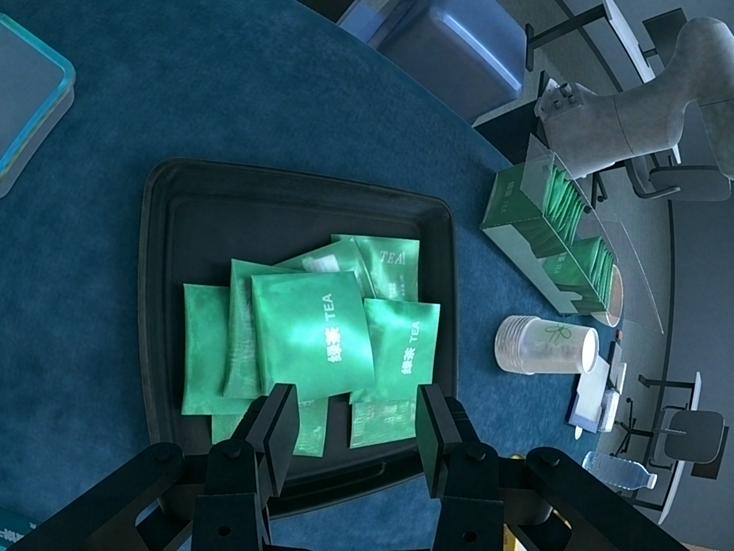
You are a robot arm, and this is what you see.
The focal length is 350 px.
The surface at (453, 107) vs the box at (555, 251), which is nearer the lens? box at (555, 251)
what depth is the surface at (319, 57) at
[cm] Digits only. 30.4
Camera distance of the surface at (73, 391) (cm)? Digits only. 18.3
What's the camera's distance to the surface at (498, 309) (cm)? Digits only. 41.7
